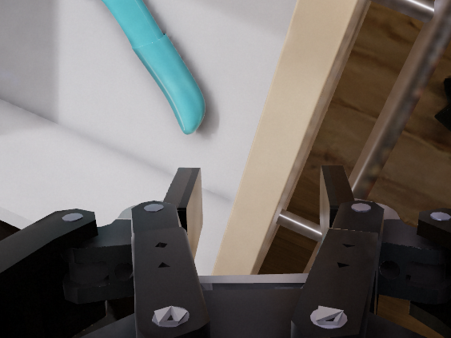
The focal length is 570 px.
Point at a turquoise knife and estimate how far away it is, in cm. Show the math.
Location: (161, 70)
Edge pixels: (143, 64), (173, 45)
Size in the image = √((173 − 143)² + (64 − 45)²) = 36 px
Actual size ≈ 2.0 cm
Distance from the camera = focal length × actual size ÷ size in the image = 570 × 2.0 ÷ 36 = 31.7 cm
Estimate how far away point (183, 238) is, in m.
0.120
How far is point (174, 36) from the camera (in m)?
0.311
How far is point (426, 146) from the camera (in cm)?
114.1
